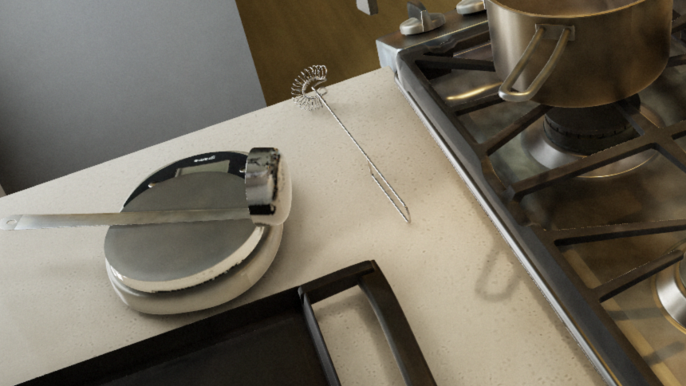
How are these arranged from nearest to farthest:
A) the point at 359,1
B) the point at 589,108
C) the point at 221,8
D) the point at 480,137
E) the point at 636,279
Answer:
the point at 636,279 < the point at 359,1 < the point at 589,108 < the point at 480,137 < the point at 221,8

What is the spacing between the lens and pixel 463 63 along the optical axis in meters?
0.907

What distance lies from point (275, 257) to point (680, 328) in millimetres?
338

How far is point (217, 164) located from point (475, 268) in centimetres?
28.6

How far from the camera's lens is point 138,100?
7.293 ft

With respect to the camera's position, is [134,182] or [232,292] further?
[134,182]

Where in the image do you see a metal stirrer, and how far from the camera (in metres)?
[324,78], 0.952 metres

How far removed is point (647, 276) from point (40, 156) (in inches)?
72.84

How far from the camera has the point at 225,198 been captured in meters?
0.818

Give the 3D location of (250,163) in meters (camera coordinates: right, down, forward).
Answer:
(-0.074, -0.024, 0.740)

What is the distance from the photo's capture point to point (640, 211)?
81.1 centimetres

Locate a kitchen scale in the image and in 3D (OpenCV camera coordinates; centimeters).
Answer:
(231, 255), at (-9.2, 5.2, 76.0)

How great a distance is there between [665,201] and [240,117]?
445 mm

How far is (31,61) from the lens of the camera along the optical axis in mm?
2090

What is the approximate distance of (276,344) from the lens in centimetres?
70.9

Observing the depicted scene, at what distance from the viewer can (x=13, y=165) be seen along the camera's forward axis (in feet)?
7.304

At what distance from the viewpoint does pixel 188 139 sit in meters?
0.981

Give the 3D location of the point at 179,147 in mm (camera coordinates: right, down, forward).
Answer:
(-173, -48, 972)

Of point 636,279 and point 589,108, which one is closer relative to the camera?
point 636,279
